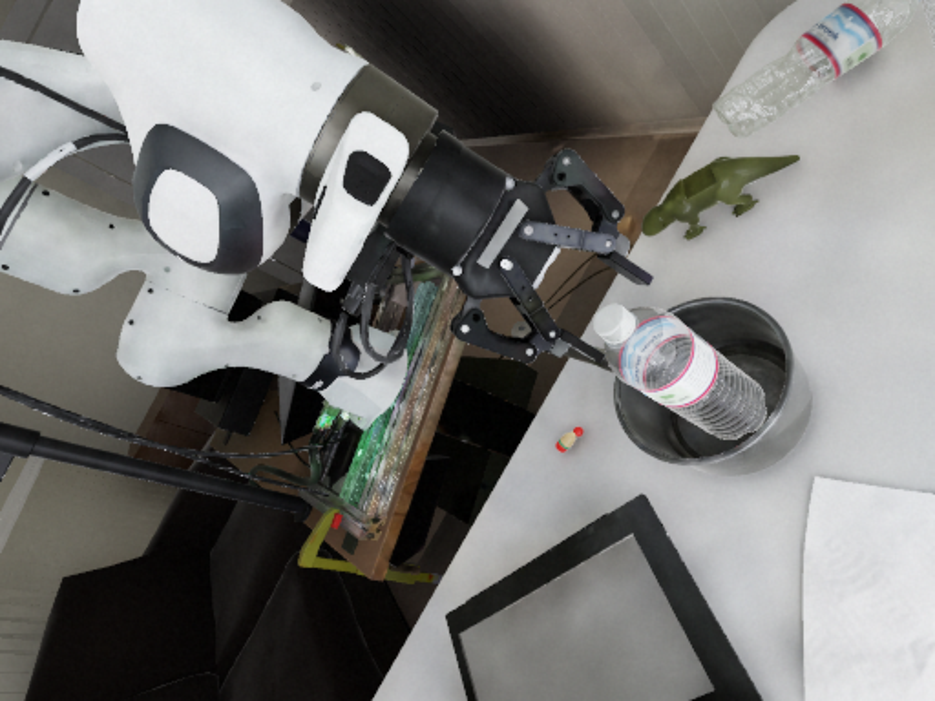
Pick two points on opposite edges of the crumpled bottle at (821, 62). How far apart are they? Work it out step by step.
True size: about 5.8 cm
Edges: (801, 34), (834, 80)
Size in the image = sqrt((834 - 801)^2 + (80 - 34)^2) = 57 px
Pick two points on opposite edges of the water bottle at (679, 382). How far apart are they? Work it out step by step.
True size: about 5.9 cm
Edges: (661, 404), (710, 345)
Size in the image = sqrt((710 - 661)^2 + (404 - 345)^2) = 77 px
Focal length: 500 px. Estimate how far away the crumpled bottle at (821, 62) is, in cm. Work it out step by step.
Distance from the camera = focal length * true size / size in the image = 500 * 5.8 / 57 = 50.9 cm
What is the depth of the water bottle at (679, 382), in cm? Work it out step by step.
Distance from the camera = focal length * true size / size in the image = 500 * 5.9 / 77 = 38.3 cm
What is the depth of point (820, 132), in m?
0.517
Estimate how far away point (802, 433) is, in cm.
40.6
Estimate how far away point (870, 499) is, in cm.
36.6
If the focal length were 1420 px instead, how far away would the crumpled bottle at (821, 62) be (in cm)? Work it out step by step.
Distance from the camera = focal length * true size / size in the image = 1420 * 5.8 / 57 = 144.5 cm
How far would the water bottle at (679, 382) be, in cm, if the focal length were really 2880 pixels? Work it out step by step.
Distance from the camera = focal length * true size / size in the image = 2880 * 5.9 / 77 = 220.7 cm
